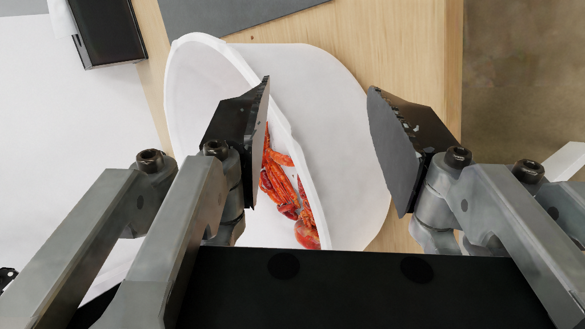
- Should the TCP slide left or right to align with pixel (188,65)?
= left
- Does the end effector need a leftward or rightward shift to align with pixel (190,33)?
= left
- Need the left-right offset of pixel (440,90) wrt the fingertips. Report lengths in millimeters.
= right 77
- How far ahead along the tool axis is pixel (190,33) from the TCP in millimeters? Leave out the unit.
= 94
